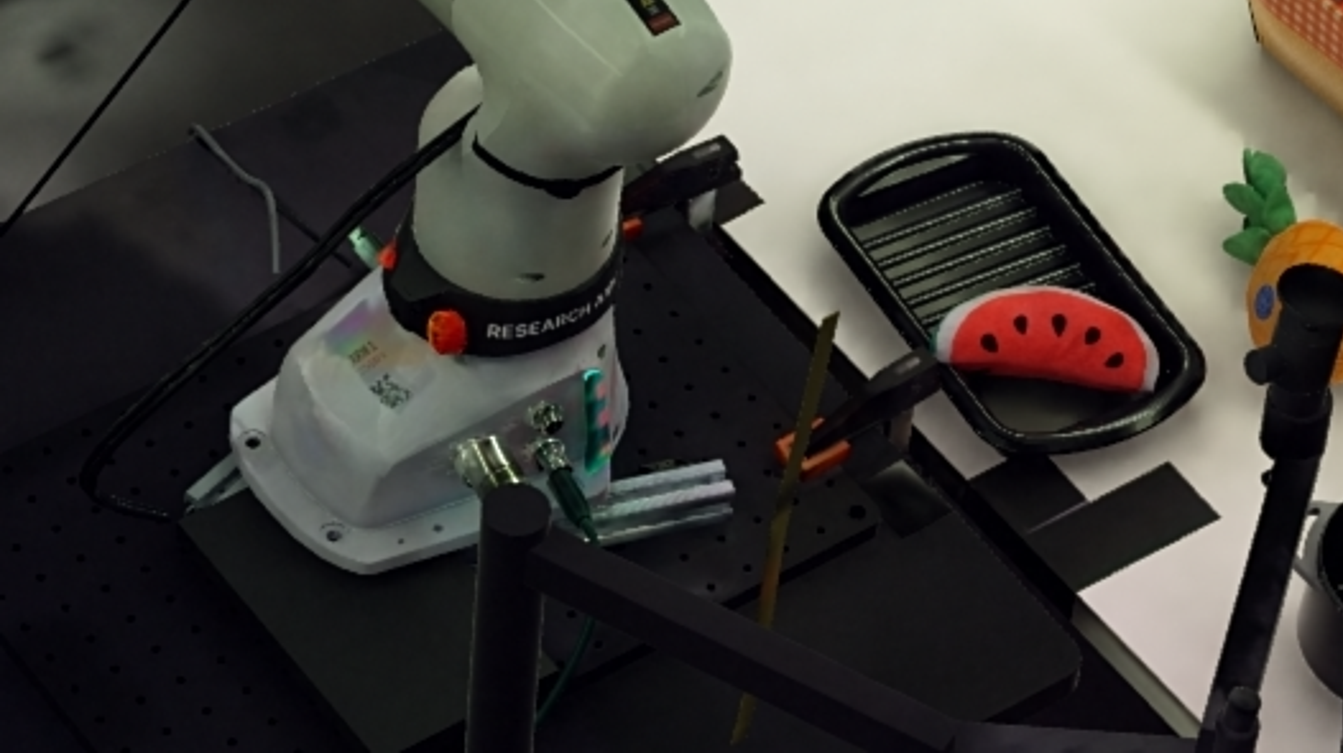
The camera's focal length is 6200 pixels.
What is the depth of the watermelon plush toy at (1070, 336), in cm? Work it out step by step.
True size ≈ 12.5 cm
Edges: (942, 319), (1156, 348)
Size in pixels = sqrt((1156 - 942)^2 + (348 - 319)^2) = 216 px
Depth = focal length * true size / size in pixels = 6200 * 12.5 / 216 = 358.8 cm
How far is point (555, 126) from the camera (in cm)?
318.5
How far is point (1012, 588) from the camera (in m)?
3.474
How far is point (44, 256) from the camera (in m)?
3.576
